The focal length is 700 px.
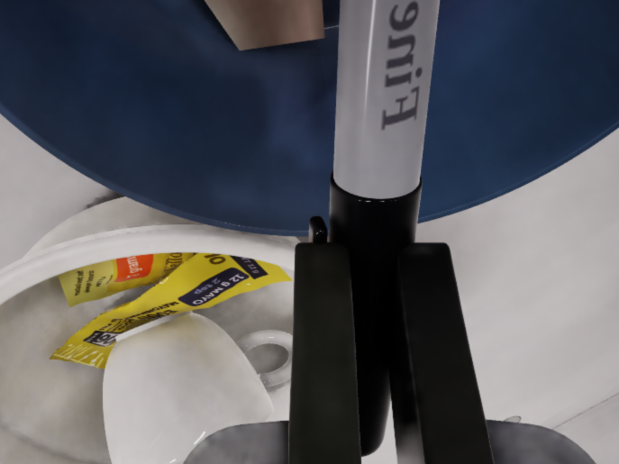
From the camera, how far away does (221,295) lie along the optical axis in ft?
0.821

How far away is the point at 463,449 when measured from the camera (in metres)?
0.071

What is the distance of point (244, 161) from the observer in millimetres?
179

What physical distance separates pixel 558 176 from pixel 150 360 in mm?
170

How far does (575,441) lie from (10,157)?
1.132ft

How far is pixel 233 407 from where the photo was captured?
24.4 cm

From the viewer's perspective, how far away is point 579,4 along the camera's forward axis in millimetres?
177

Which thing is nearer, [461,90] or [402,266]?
[402,266]

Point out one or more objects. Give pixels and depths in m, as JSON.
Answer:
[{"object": "small white mug", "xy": [153, 427], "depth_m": 0.237}]

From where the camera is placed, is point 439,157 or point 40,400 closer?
point 439,157

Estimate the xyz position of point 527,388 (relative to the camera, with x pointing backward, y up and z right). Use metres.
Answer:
(-0.382, -0.086, 0.120)

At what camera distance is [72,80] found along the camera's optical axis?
0.154 metres

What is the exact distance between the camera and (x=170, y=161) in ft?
0.551

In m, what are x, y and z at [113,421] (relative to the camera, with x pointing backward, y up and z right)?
(-0.246, -0.067, -0.070)

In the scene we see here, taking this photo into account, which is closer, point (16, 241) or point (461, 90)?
point (461, 90)

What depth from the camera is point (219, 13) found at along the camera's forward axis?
185mm

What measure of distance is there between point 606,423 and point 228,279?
27.0cm

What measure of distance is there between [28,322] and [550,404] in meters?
0.287
